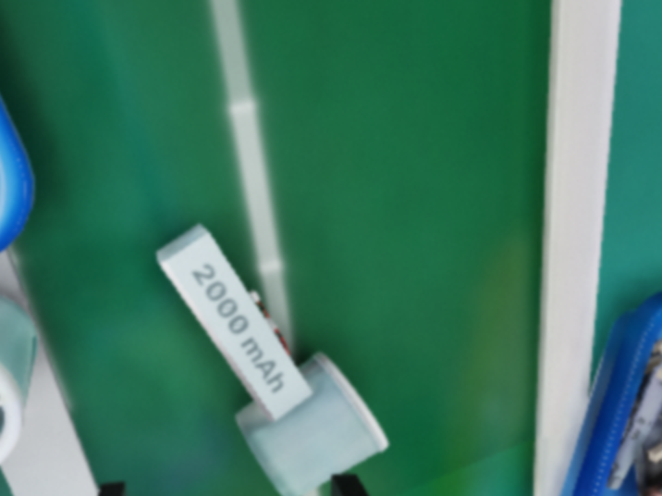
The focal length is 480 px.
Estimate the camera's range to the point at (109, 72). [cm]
19.3 cm
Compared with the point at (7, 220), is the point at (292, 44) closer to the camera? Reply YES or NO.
NO
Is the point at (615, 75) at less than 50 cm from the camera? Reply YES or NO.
YES
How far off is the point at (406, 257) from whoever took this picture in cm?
30.2 cm
